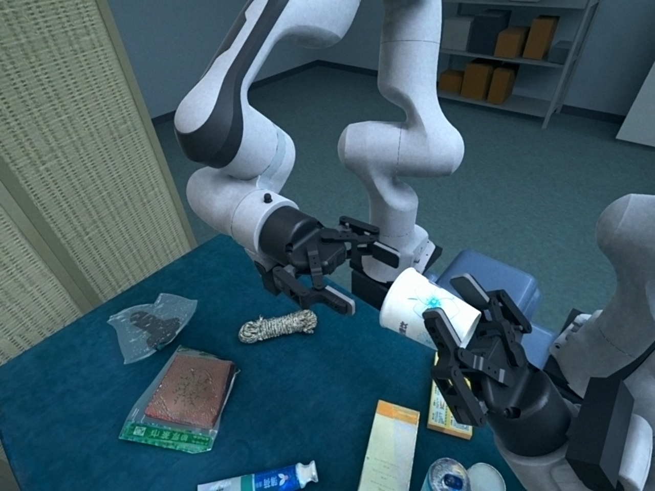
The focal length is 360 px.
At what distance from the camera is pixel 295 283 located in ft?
1.319

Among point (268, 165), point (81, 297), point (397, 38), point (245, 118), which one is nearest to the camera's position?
point (245, 118)

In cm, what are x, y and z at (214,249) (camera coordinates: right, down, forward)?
(-33.8, 1.1, 107.7)

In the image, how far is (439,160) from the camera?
70.0 cm

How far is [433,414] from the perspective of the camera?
2.188 feet

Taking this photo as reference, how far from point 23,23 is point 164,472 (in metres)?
1.118

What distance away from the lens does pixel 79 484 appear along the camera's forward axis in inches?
24.48

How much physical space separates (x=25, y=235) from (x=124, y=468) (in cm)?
79.2

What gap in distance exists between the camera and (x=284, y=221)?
450 mm

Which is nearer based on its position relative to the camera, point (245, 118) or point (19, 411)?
point (245, 118)

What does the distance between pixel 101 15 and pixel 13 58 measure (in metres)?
0.285

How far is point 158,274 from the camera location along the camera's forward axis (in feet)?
3.294

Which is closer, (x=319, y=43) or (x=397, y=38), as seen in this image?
(x=319, y=43)

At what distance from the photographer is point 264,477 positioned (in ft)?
1.941

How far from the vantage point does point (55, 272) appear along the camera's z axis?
3.799 feet

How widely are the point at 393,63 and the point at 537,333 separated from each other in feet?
3.388

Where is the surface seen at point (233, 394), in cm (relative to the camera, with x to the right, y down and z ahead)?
(-19.1, 30.3, 73.3)
